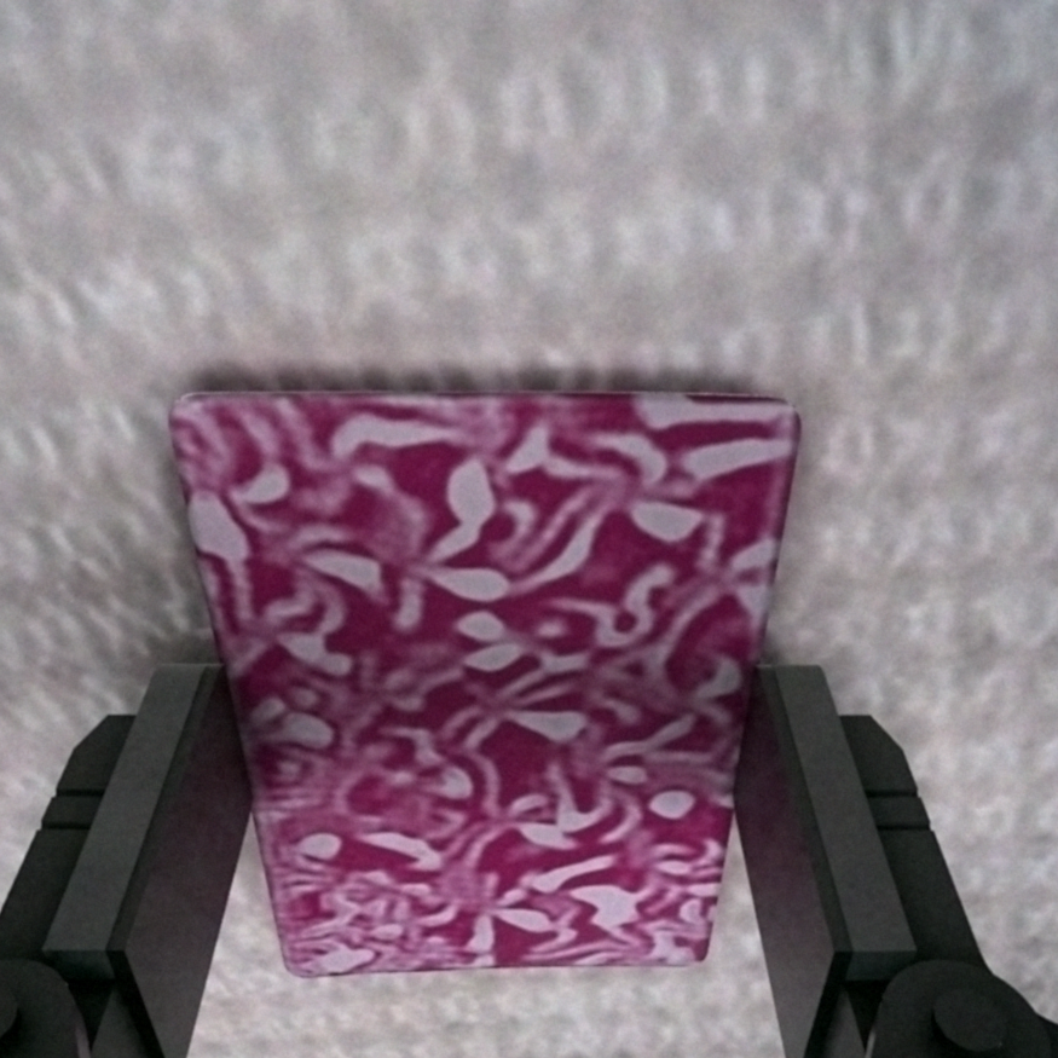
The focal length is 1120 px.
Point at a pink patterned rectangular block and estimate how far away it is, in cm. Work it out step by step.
Location: (406, 669)
Edge pixels: (230, 684), (750, 684)
Apparent size = 750 - 230 = 520 px
Real size ~ 5.6 cm
Distance = focal length * real size / apparent size = 1120 * 5.6 / 520 = 12.1 cm
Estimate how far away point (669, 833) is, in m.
0.135
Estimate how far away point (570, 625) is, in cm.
11.5
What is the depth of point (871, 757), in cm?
11.1
